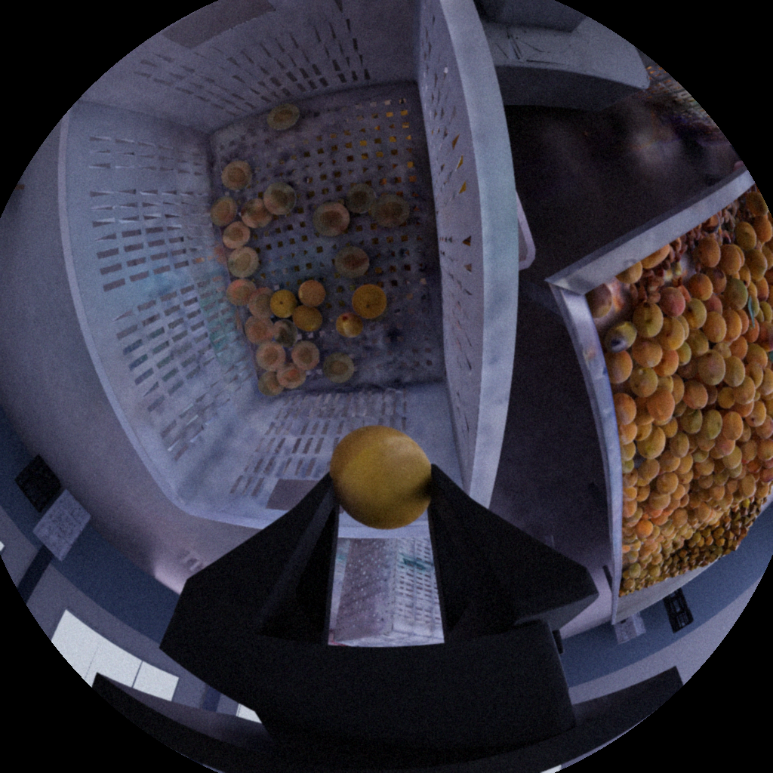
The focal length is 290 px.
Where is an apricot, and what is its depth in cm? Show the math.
Location: (366, 306)
Edges: (357, 289), (381, 313)
Span in pixels = sqrt((381 - 357)**2 + (313 - 289)**2) = 34 px
True span ~ 4.4 cm
Depth = focal length * true span / span in pixels = 290 * 4.4 / 34 = 37.5 cm
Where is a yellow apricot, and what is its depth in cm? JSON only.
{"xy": [363, 473], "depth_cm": 9.1}
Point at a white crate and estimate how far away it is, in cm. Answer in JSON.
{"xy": [434, 417], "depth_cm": 38.1}
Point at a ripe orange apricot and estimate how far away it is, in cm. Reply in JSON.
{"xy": [660, 401], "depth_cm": 25.6}
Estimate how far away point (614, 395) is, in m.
0.31
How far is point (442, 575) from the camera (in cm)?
8.2
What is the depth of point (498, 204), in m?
0.11
